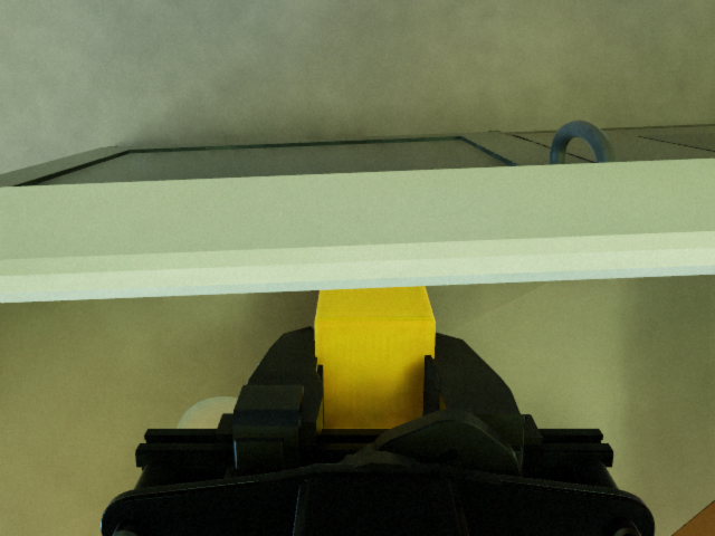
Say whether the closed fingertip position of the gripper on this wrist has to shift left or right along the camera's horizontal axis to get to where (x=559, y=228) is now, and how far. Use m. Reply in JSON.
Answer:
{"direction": "right", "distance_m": 0.034}

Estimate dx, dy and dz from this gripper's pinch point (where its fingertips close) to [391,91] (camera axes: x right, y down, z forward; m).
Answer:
(0.027, -0.189, 0.446)

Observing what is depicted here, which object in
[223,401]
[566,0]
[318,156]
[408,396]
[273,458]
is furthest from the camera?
[566,0]

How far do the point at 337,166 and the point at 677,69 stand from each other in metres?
0.39

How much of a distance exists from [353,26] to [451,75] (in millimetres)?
98

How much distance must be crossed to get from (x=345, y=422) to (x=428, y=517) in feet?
0.20

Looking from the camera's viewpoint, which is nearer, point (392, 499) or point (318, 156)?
point (392, 499)

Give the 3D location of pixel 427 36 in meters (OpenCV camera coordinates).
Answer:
(0.062, -0.206, 0.627)

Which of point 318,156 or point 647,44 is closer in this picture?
point 318,156

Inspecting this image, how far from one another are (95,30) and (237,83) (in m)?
0.13

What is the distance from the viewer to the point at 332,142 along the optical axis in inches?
22.29

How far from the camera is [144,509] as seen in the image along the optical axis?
0.13 metres

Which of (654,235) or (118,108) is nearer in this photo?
(654,235)

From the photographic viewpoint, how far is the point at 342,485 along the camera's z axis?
12.4 cm

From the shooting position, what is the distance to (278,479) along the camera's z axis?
127mm

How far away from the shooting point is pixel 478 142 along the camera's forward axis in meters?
0.51

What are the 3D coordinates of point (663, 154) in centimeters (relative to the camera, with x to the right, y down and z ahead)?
(18.1, -6.7, 41.7)

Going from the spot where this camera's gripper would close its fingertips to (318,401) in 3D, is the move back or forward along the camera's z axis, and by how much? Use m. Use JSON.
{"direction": "back", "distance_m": 0.040}

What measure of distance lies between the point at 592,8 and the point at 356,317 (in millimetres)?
555

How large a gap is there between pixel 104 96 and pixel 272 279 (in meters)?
0.58

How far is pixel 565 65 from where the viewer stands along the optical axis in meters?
0.63

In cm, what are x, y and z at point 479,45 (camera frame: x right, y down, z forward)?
(10.9, -19.9, 62.9)

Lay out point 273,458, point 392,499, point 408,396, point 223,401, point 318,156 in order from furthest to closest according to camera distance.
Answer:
point 318,156
point 223,401
point 408,396
point 273,458
point 392,499

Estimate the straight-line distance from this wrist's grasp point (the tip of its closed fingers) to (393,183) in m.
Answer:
0.05

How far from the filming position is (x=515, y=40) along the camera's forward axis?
0.63 meters

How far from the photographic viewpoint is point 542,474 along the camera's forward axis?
15.0cm

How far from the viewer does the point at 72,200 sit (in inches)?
7.50
